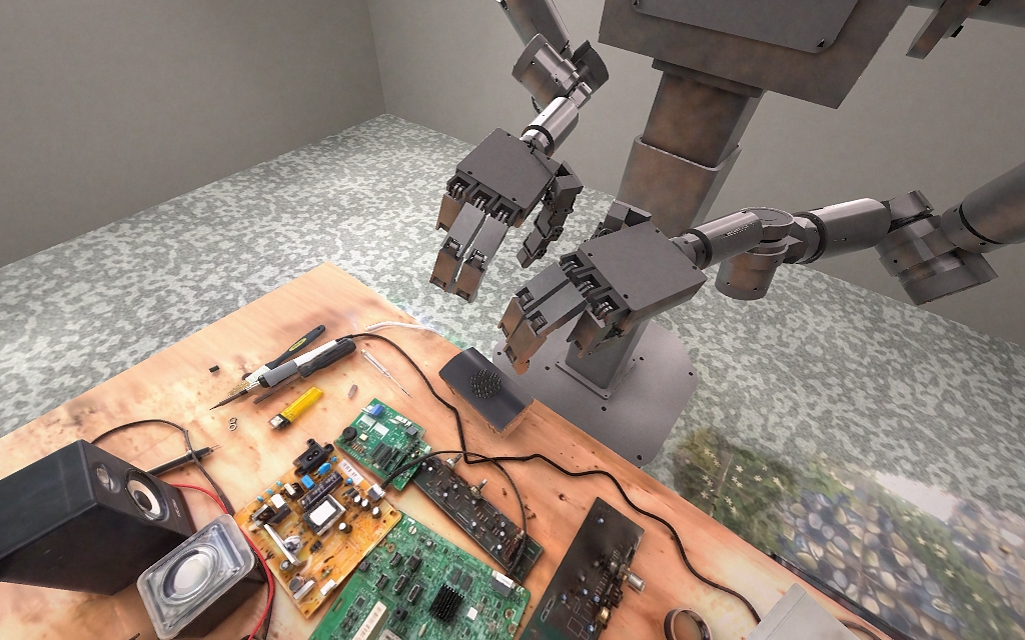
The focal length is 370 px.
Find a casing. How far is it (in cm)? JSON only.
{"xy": [489, 386], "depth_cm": 53.7}
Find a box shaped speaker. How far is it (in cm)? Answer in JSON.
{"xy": [173, 606], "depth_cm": 35.7}
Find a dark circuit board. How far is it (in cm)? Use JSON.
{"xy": [594, 570], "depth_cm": 45.3}
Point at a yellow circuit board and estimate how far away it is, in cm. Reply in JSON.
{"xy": [304, 537], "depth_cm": 45.5}
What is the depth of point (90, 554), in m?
0.358
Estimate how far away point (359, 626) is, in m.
0.404
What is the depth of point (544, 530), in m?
0.482
